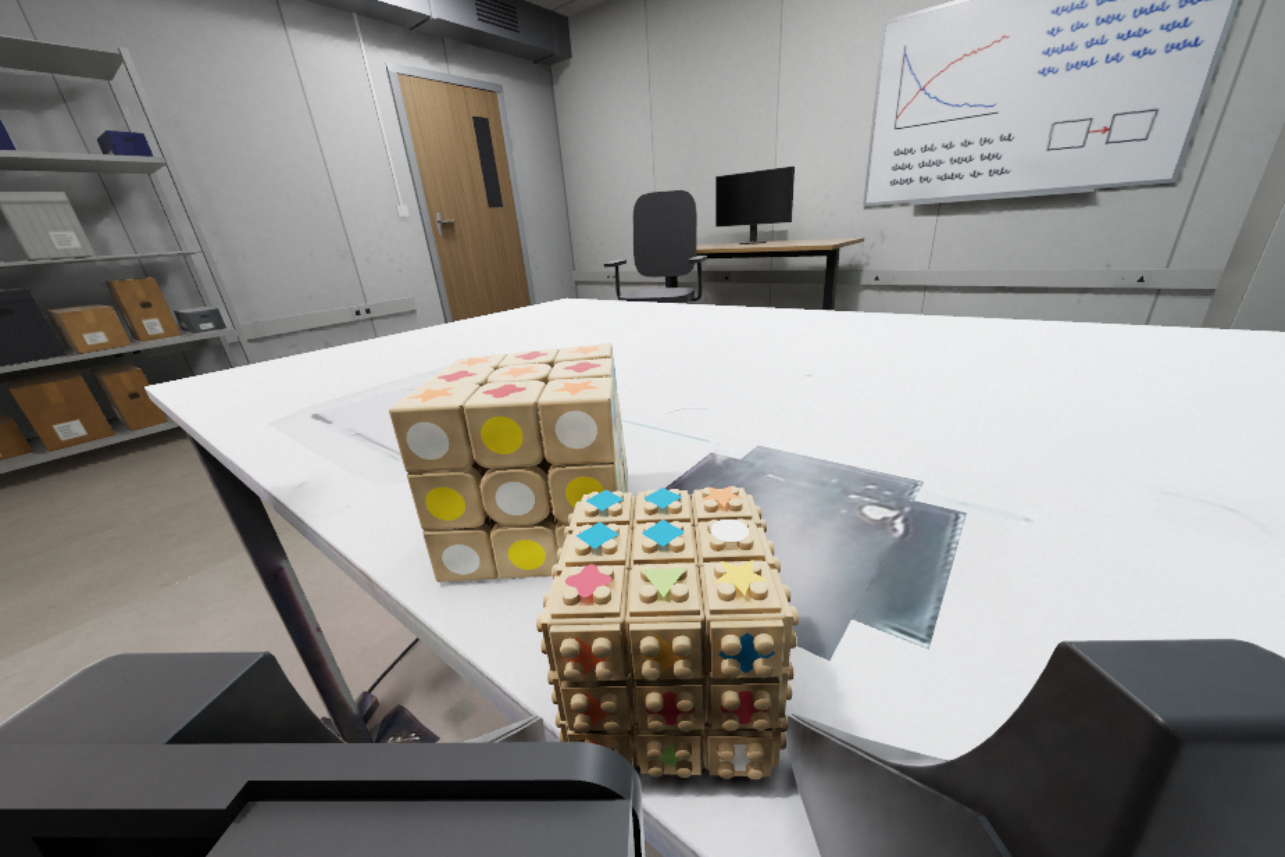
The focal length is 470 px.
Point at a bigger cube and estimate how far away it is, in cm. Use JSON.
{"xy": [482, 459], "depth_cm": 19.7}
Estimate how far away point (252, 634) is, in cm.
123.4
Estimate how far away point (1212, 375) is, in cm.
40.4
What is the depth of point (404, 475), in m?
0.332
